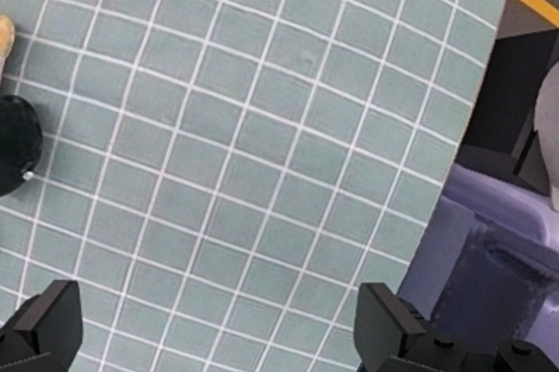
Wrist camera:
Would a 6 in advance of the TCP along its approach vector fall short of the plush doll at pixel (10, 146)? Yes
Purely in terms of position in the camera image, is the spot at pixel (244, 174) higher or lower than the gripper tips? Higher
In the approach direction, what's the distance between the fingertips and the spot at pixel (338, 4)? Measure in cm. 25.3 cm
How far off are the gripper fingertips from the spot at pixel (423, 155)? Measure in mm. 308 mm
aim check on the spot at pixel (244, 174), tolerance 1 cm No
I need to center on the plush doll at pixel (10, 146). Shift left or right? Left
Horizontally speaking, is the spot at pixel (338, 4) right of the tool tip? Yes
